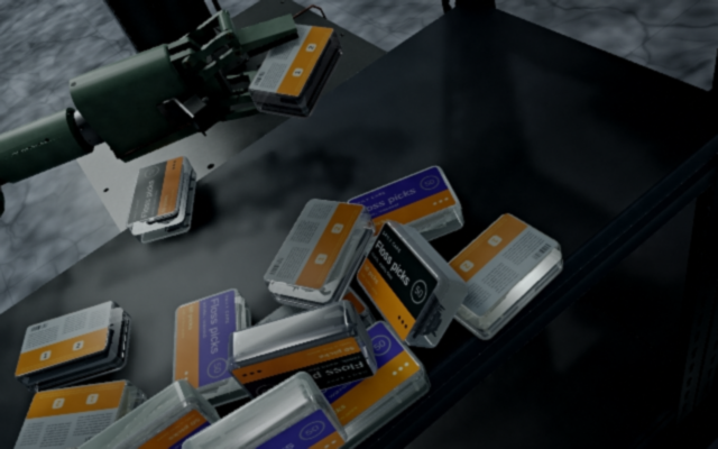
the clear floss pick box near (322,245) or the spot at (705,396) nearer to camera The clear floss pick box near (322,245).
Need depth of the spot at (652,92) from the camera. 582 millimetres.
depth from camera for the spot at (51,271) 1567 millimetres.
Is distance camera to the spot at (439,120) smaller than 1500 millimetres? Yes.
Camera-to-spot at (34,216) range? 1739 millimetres.
is the spot at (500,247) behind the spot at (378,33) depth-wise No.
